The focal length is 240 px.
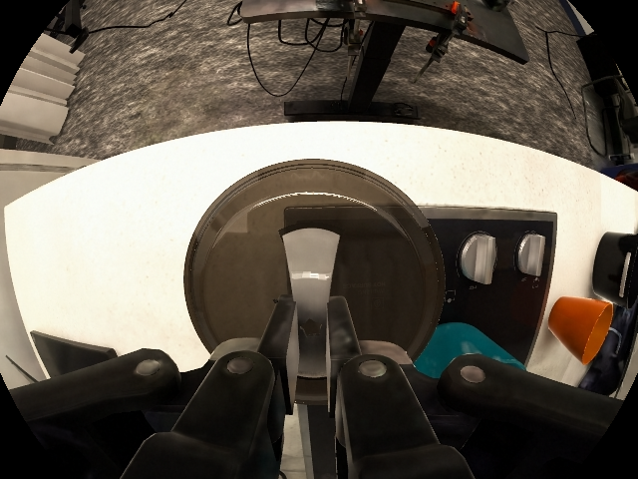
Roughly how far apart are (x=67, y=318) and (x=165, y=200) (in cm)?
29.5

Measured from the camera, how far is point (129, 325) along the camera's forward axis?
19.7cm

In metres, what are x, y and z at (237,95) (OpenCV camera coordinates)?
(-0.402, -0.712, 0.981)

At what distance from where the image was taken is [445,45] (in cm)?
30.0

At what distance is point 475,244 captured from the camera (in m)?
0.172

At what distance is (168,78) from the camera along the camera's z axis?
95.7 cm

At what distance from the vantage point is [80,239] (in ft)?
0.608

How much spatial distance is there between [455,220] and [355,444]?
0.193 metres

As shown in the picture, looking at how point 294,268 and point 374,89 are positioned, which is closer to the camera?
point 294,268

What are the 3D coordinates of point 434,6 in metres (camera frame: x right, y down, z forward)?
(0.210, -0.426, 0.247)

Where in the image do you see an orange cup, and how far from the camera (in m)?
(570, 326), 0.148 m

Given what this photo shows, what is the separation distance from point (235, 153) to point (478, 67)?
5.216 feet

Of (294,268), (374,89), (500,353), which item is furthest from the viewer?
(374,89)

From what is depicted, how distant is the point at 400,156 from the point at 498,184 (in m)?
0.106

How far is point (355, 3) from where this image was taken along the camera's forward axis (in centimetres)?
22.5

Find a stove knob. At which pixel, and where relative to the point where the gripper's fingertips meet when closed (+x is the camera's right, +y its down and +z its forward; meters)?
(483, 253), offset (0.137, -0.017, 0.079)

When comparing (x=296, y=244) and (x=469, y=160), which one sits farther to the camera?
(x=469, y=160)

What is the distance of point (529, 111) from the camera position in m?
0.953

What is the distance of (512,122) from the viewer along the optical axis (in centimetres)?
97.2
